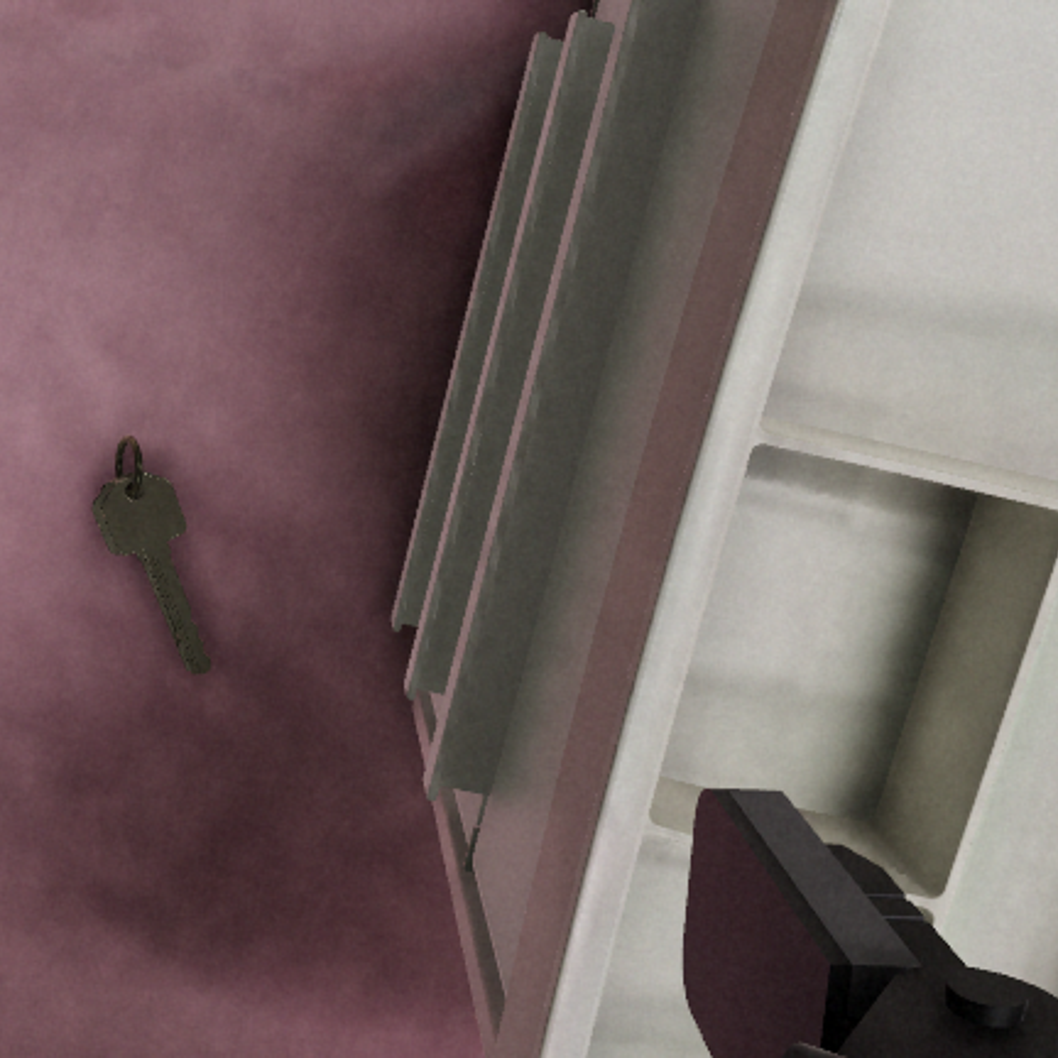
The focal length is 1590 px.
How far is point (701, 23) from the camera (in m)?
0.288
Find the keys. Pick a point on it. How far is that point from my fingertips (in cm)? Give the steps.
Where the fingertips would meet: pixel (281, 856), depth ≈ 15.3 cm
Keys: pixel (121, 513), depth ≈ 42.7 cm
Ahead = object depth − fingertip depth = 42.7 − 15.3 = 27.4 cm
Right of the fingertips ≈ -4.7 cm
Down from the fingertips ≈ -3.6 cm
Distance = √(ahead² + right² + down²) = √(27.4² + (-4.7)² + (-3.6)²) = 28.0 cm
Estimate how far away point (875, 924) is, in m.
0.119
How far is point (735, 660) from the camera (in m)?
0.232
